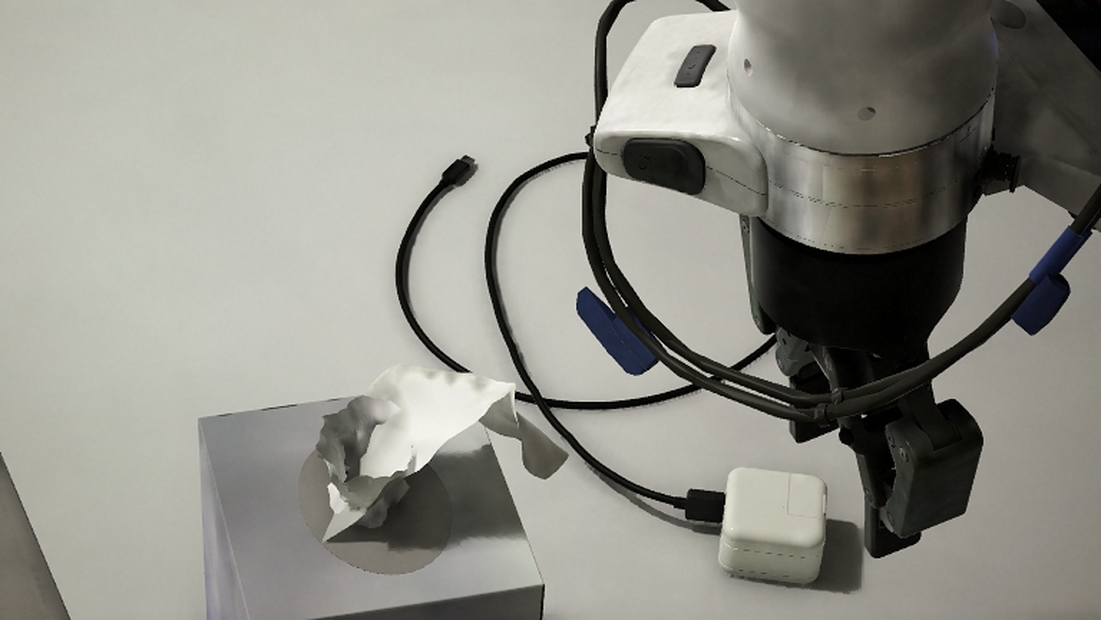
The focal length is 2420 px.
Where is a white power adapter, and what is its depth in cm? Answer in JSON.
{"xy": [766, 531], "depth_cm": 104.8}
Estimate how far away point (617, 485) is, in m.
1.10
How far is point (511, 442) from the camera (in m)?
1.12
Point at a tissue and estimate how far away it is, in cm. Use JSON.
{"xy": [382, 424], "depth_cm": 90.7}
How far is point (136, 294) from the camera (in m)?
1.19
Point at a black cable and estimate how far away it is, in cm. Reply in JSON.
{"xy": [605, 471], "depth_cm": 109.6}
